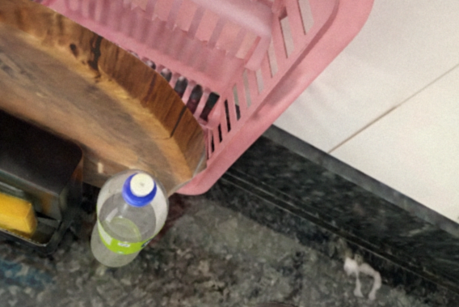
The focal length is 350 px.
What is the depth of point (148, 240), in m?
0.311
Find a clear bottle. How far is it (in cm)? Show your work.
Pixel: (122, 230)
Opposite edges: (97, 213), (163, 224)
Size in the image = sqrt((163 - 97)^2 + (224 - 213)^2) = 67 px
Actual size: about 5.7 cm
Distance = focal length * actual size / size in the image = 350 * 5.7 / 67 = 29.8 cm
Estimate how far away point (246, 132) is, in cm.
34.3
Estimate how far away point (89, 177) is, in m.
0.449
